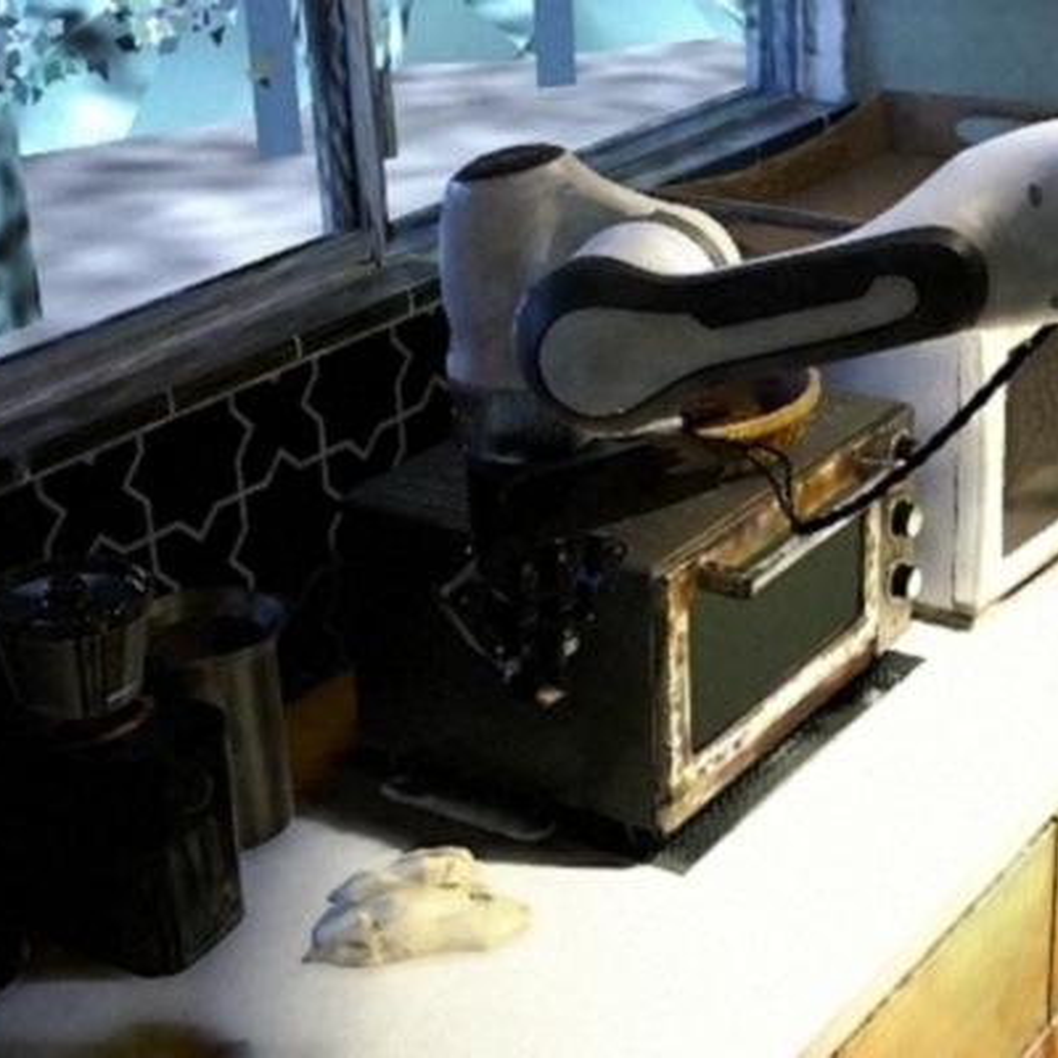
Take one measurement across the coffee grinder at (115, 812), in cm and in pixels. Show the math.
Actual size ≈ 31.0 cm
Edges: (83, 555), (136, 975)
Size in pixels = √((136 − 83)² + (975 − 555)²) = 423 px
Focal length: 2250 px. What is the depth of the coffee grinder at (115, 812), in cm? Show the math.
Depth = focal length × actual size / size in pixels = 2250 × 31.0 / 423 = 164.9 cm
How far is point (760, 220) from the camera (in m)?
2.115
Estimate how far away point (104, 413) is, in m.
1.775
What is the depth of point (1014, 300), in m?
1.199
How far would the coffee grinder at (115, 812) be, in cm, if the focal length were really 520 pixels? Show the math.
Depth = focal length × actual size / size in pixels = 520 × 31.0 / 423 = 38.1 cm
